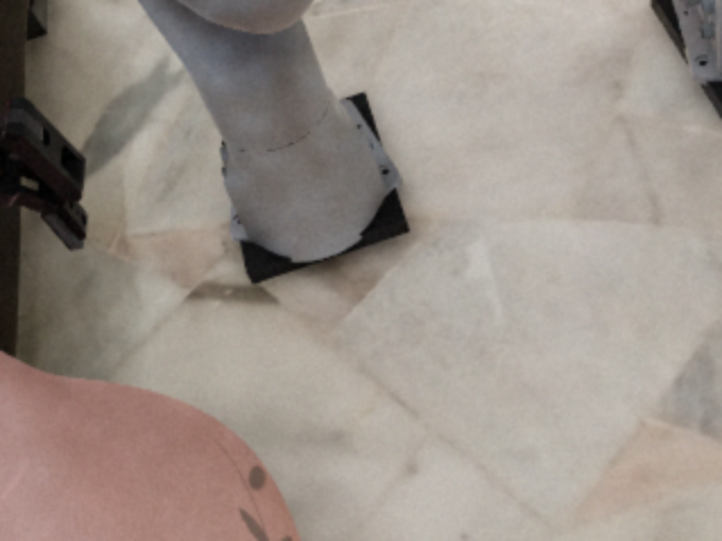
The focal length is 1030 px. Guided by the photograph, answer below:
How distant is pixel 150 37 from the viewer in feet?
4.513

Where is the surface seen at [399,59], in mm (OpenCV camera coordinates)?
(45, -242, 1220)

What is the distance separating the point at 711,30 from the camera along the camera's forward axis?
1041 mm

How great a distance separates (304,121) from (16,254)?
0.337 m

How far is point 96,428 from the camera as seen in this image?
69.6 centimetres

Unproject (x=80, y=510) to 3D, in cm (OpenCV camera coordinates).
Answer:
(-17.7, 15.2, 64.2)

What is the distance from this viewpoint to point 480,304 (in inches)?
38.32

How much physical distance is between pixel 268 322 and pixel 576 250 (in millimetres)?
310

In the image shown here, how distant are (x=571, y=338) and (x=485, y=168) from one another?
23.6 cm

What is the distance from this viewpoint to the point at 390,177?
3.515 ft

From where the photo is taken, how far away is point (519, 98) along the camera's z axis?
1130mm

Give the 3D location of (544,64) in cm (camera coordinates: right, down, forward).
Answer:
(20.2, -22.5, 115.3)

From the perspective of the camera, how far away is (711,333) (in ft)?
2.917

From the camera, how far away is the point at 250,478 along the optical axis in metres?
0.760

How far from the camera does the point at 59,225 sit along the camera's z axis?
0.589 meters
